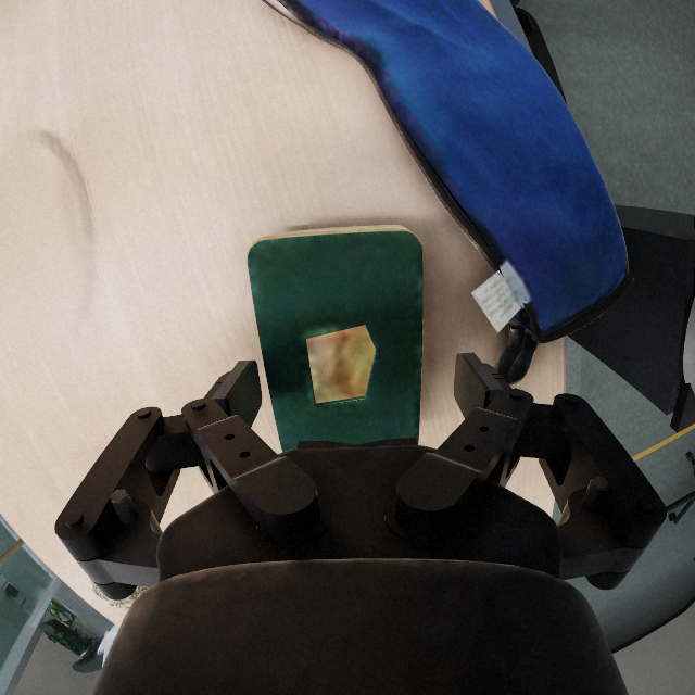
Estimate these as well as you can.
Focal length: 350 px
**Question:** Please tell me the depth of the point at (484, 656) as seen from the camera. Measure in millimeters.
**Answer:** 18 mm

**Question:** Please tell me the depth of the point at (61, 144) as seen from the camera.
A. 132 mm B. 576 mm C. 352 mm D. 215 mm
**Answer:** A

**Question:** Please tell me the depth of the point at (104, 425) as seen from the camera.
A. 105 mm B. 205 mm
**Answer:** B

**Question:** Please tell me the depth of the point at (51, 364) as seen from the camera.
A. 187 mm B. 129 mm
**Answer:** A

**Question:** Please tell me the depth of the point at (477, 126) as seen from the camera.
A. 84 mm B. 40 mm C. 121 mm D. 58 mm
**Answer:** C

**Question:** Please tell me the depth of the point at (531, 177) as seen from the camera.
A. 284 mm B. 127 mm C. 190 mm
**Answer:** B

